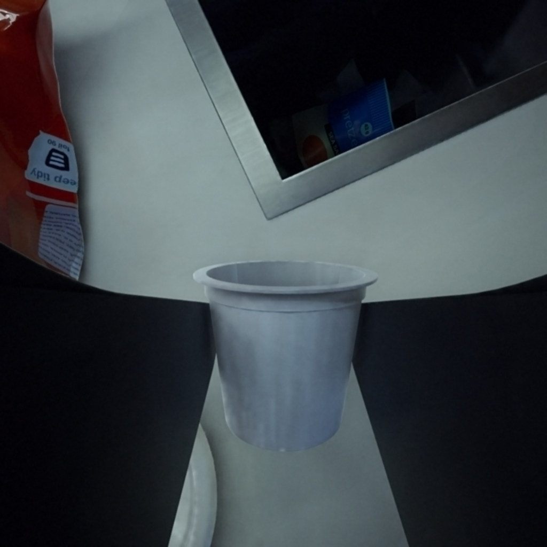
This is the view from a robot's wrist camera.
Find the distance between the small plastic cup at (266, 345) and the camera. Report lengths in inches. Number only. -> 3.1
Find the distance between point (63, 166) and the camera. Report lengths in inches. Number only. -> 6.9
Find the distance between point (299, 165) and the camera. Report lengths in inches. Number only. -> 21.2
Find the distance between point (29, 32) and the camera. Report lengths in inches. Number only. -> 6.0
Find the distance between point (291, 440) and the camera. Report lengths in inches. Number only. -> 3.3
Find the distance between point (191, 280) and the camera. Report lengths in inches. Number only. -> 7.4
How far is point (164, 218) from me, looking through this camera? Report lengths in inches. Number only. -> 7.4
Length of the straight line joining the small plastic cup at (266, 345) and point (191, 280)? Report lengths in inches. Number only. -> 4.7
